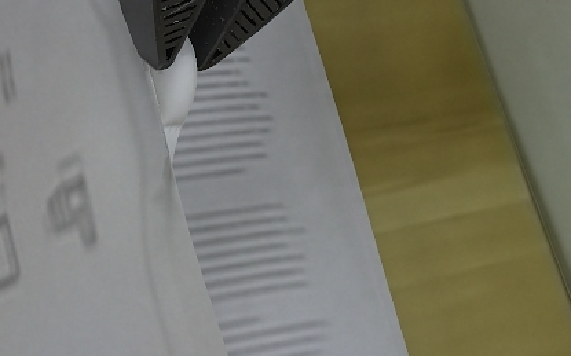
- camera range to pixel column 43, row 87: 34.7 cm
- lens-to-pixel column 238, row 289 distance: 51.7 cm
- distance from camera to pixel column 121, row 150: 32.8 cm
- pixel column 248, row 348 to pixel column 24, row 87 dist: 19.9 cm
- farther target (pixel column 248, row 348, pixel column 24, row 87): pixel column 248, row 348
